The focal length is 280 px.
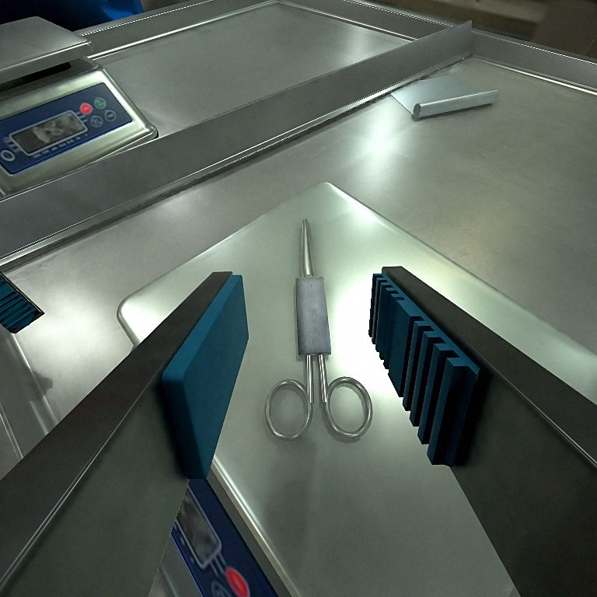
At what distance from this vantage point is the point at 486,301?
0.546ft

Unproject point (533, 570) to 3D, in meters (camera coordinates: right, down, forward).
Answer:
(0.026, 0.030, 0.030)

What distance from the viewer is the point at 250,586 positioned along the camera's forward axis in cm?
14.1

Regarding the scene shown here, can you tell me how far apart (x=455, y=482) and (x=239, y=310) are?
12.0cm

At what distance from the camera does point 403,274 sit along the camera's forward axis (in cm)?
7.3

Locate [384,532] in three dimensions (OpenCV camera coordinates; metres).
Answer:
(0.034, 0.093, 0.110)

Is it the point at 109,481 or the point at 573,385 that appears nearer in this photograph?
the point at 109,481

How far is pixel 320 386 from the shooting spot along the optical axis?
13.6cm

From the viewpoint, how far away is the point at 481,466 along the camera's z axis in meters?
0.039

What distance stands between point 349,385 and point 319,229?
0.110 metres

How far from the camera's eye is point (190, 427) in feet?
0.136

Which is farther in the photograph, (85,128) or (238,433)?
(85,128)

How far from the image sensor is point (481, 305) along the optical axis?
0.541 ft

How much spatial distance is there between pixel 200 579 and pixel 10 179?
1.652 ft

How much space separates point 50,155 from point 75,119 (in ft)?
0.215

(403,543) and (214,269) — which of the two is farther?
(214,269)

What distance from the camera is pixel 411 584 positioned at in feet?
0.338

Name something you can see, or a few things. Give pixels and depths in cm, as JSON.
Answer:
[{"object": "steel scissors", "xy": [315, 336], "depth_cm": 14.7}, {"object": "metal sheet", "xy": [434, 102], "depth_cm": 50.1}, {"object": "scale weighing pan", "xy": [52, 41], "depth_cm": 39.1}]
